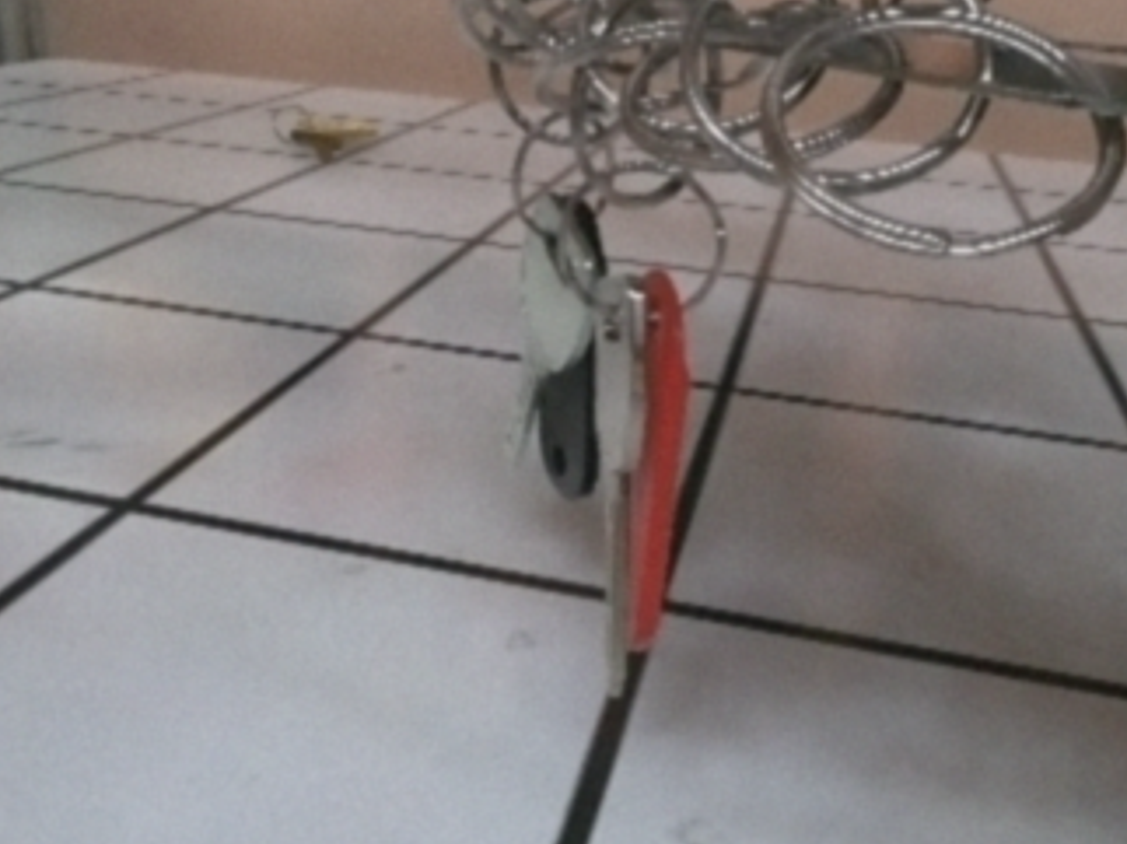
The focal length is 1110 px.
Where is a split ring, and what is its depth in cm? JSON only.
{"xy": [589, 173], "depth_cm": 11.7}
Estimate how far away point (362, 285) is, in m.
0.335
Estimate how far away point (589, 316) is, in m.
0.161
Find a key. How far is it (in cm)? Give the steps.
Pixel: (624, 355)
Edges: (621, 273), (621, 689)
Apparent size = 689 - 273 = 416 px
True size ≈ 5.1 cm
Depth = focal length · true size / apparent size = 1110 · 5.1 / 416 = 13.6 cm
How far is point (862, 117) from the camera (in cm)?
8.5
